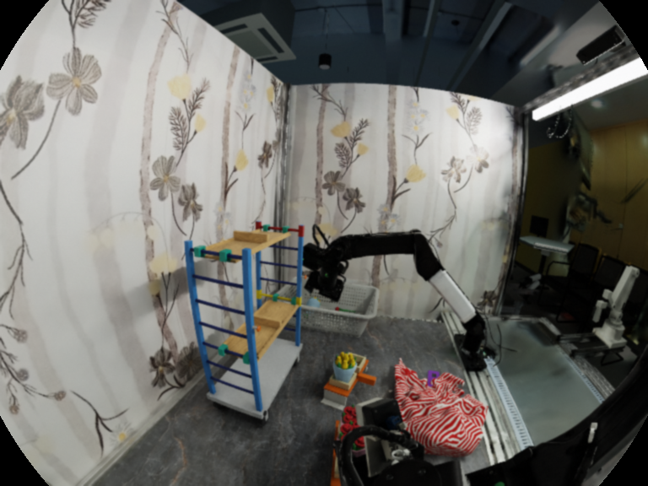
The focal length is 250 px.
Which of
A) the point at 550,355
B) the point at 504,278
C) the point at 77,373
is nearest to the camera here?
the point at 77,373

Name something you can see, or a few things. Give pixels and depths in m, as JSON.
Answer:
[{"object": "orange holder", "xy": [331, 394], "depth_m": 0.516}, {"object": "trolley", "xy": [233, 391], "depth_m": 0.456}, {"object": "shelf", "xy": [246, 238], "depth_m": 0.476}, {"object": "tulips", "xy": [343, 372], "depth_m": 0.506}]

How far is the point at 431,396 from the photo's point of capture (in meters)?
0.463

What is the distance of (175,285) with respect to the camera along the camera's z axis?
0.535 metres

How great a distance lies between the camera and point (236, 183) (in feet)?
2.492

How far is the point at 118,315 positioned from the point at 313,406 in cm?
46.6

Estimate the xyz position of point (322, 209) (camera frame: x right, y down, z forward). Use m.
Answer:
(-0.005, -0.137, 1.031)

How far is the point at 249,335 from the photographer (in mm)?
369

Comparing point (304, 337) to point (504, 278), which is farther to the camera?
point (504, 278)

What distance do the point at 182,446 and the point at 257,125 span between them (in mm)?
959

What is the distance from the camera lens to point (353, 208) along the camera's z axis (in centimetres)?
100.3

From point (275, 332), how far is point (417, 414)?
354mm

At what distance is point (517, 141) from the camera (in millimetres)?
782

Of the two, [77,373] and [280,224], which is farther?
[280,224]

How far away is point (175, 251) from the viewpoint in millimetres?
531

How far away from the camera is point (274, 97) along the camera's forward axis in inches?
35.24

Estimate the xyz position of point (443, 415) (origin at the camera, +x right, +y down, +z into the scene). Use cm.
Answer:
(23.8, 34.4, 38.3)

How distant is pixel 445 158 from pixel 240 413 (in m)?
1.067
